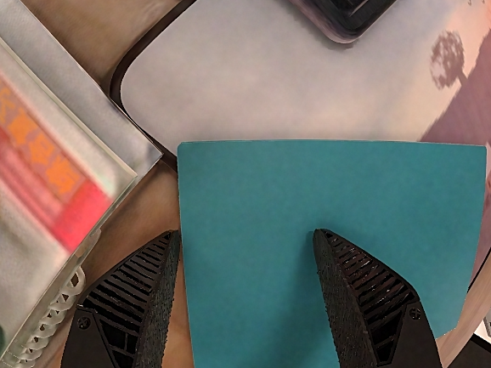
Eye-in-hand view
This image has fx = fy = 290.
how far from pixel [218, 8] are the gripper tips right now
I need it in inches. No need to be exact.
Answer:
4
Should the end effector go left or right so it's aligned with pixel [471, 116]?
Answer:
right
